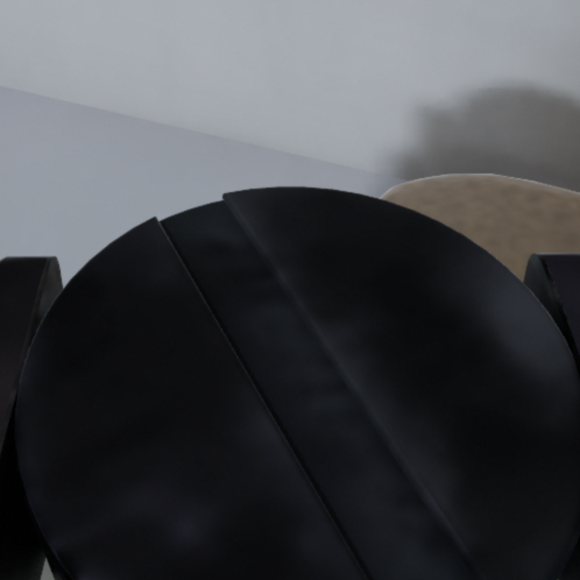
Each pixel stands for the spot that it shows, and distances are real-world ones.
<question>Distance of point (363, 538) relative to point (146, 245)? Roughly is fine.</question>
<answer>Approximately 4 cm.</answer>
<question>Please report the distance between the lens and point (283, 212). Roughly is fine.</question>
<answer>Approximately 10 cm.</answer>
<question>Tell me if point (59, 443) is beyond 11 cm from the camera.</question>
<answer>Nope.</answer>
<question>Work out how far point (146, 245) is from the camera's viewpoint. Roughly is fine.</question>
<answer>Approximately 10 cm.</answer>
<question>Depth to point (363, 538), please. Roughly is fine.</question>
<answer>Approximately 8 cm.</answer>
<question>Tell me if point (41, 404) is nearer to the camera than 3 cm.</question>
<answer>Nope.</answer>
